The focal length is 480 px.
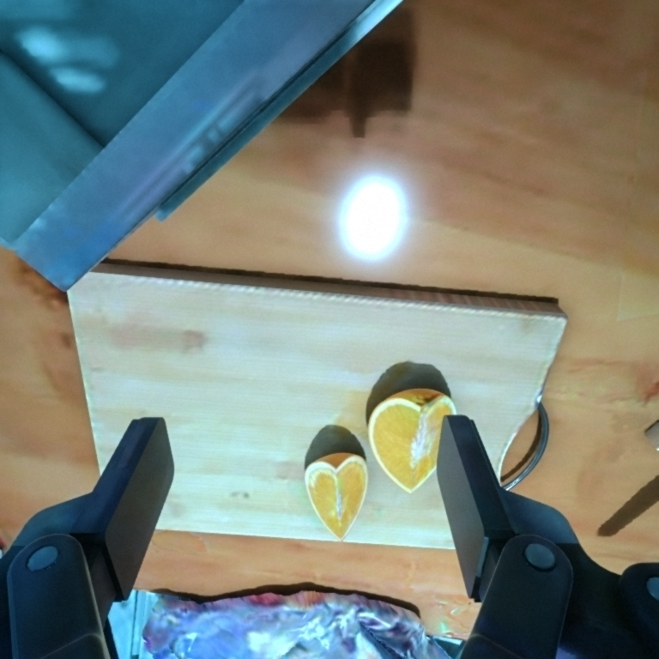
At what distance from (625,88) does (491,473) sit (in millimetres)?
266

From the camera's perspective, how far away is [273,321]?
1.062 ft

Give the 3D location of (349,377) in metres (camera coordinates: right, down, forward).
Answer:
(0.014, 0.035, 0.345)

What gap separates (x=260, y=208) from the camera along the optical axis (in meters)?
0.304

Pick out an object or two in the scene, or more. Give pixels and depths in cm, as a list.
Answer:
- cut orange (416, 435): 31.8 cm
- orange wedge (332, 480): 34.6 cm

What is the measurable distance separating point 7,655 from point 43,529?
0.021 metres

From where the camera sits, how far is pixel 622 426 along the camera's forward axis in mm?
385

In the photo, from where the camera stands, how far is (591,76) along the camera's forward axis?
267mm

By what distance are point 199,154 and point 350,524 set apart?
329 millimetres

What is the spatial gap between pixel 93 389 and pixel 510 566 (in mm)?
336

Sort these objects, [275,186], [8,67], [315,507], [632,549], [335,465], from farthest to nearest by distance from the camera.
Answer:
1. [632,549]
2. [315,507]
3. [335,465]
4. [275,186]
5. [8,67]

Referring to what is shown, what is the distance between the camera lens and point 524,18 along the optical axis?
0.254m

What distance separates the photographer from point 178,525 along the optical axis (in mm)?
421

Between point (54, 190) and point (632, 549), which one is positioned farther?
point (632, 549)

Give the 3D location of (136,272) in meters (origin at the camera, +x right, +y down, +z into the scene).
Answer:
(-0.125, -0.037, 0.314)

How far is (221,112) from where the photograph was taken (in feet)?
0.361

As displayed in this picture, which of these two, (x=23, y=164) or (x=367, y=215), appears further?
(x=367, y=215)

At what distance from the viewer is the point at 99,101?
18.4cm
